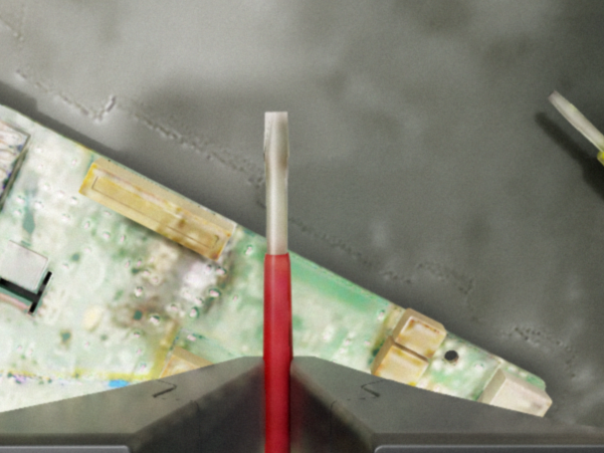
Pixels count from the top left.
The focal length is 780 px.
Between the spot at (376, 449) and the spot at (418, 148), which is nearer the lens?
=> the spot at (376, 449)
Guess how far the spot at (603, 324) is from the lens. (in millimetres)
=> 195 mm
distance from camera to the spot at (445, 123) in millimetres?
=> 181 mm
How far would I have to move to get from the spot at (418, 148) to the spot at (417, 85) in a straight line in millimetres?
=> 15 mm
